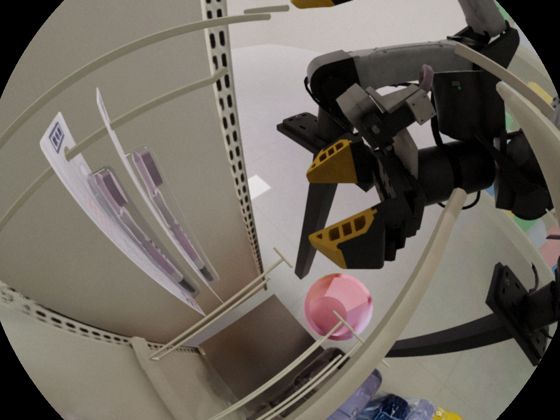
How much is the distance from the spot at <498, 185> to the lilac toothbrush packet @ <163, 203>? Reply in plain English.

I get 10.3 in.

What's the distance from my viewpoint to the lilac toothbrush packet @ <163, 203>? Reply in plain English.

It's roughly 4.5 in from the lens.

Between the spot at <373, 375> and the spot at <498, 185>, which is nearer the lens? Reply in plain English.

the spot at <498, 185>

Is the spot at <415, 340> less than 40 in out from the lens?

Yes.

Depth reading at the spot at <365, 413>? Reply in plain English.

I'd say 13.6 in.

How far is it from the spot at <419, 75> over to the spot at <365, 255>? Reply in plain English.

Looks like 7.1 in.

Give the depth of the spot at <339, 264> relative to the camera. Reply in plain English.

The depth is 6.5 in.

